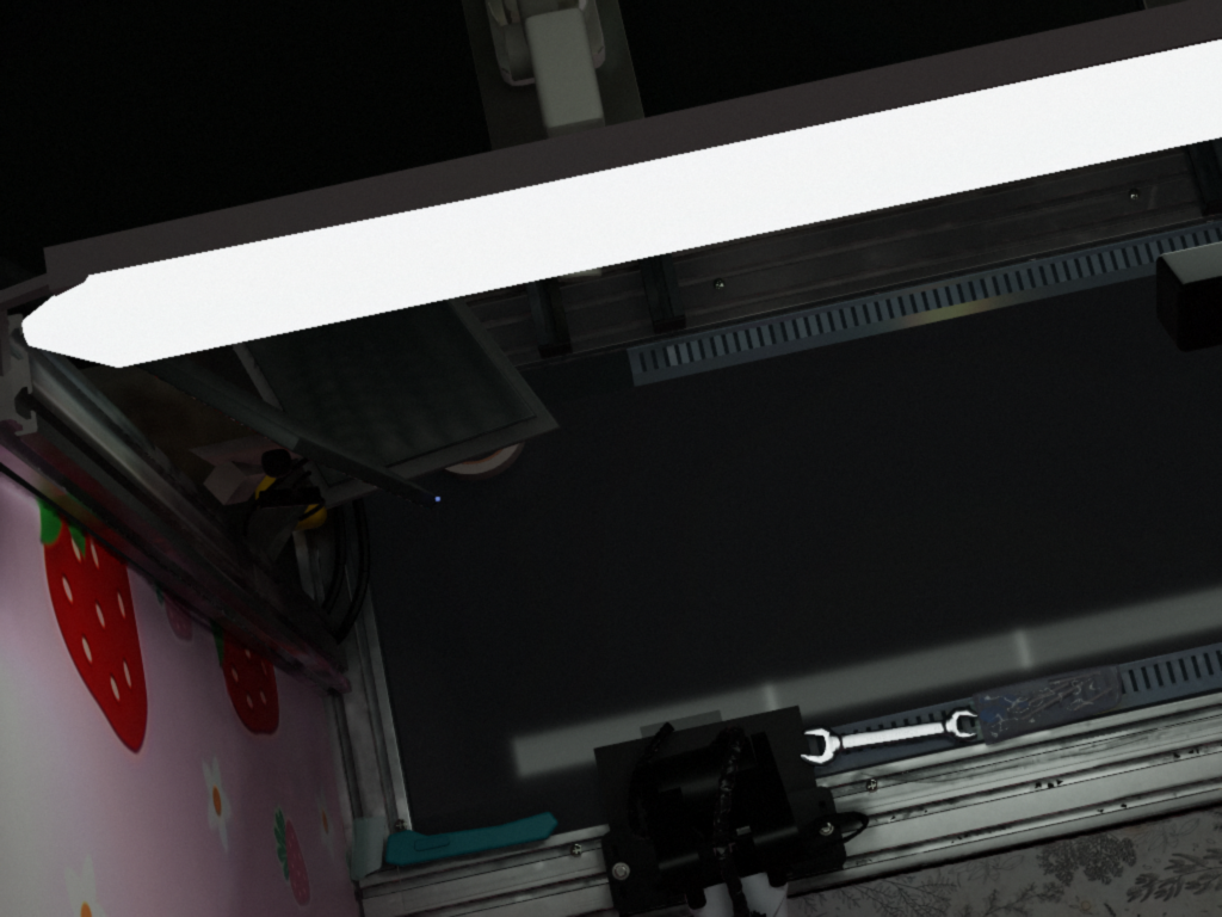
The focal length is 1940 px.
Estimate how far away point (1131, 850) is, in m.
1.640
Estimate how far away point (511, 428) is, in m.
1.371
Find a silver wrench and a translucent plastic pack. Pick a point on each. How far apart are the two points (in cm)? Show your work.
Silver wrench: at (834, 739), depth ~ 166.2 cm
Translucent plastic pack: at (1079, 695), depth ~ 165.8 cm
Offset across the image ~ 21.2 cm
Depth offset = 166.2 - 165.8 = 0.4 cm
Total distance = sqrt(offset across the image**2 + depth offset**2) = sqrt(21.2**2 + 0.4**2) = 21.2 cm
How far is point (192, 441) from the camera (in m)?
1.783
